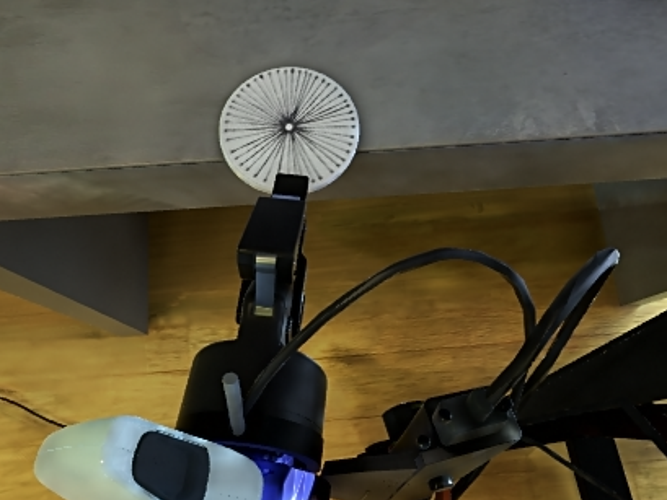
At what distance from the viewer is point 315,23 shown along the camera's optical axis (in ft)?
1.30

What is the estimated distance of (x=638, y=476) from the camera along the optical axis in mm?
1012

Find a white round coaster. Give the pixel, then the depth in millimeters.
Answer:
[291, 122], 356 millimeters

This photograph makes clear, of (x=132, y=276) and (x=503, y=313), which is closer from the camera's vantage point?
(x=132, y=276)

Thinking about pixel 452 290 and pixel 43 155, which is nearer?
pixel 43 155

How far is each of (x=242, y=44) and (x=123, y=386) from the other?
868 millimetres

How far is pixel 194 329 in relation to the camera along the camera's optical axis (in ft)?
3.44

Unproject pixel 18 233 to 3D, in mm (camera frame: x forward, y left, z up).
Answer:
(572, 402, 21)

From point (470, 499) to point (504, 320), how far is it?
39.8 cm

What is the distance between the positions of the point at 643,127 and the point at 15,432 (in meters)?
1.19

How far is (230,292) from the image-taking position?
1084 millimetres

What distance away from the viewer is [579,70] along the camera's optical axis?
395 millimetres

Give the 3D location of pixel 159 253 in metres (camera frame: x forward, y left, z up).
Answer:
(1.105, 0.421, -0.010)

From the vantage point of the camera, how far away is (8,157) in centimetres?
34.3

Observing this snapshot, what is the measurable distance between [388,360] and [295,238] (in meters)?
0.88

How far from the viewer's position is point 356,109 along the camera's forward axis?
37.3cm

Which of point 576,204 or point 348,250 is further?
point 576,204

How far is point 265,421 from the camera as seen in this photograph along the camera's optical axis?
0.20 m
